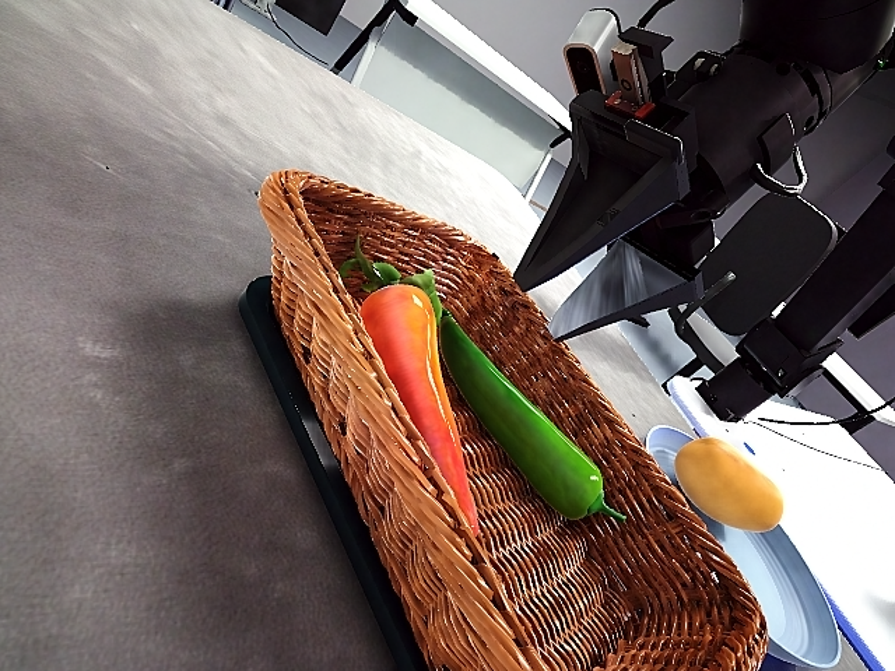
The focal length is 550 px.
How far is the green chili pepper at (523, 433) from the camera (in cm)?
30.7
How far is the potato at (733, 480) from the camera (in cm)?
44.3
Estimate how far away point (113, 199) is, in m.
0.290
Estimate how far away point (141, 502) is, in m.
0.193
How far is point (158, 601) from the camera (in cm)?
17.5
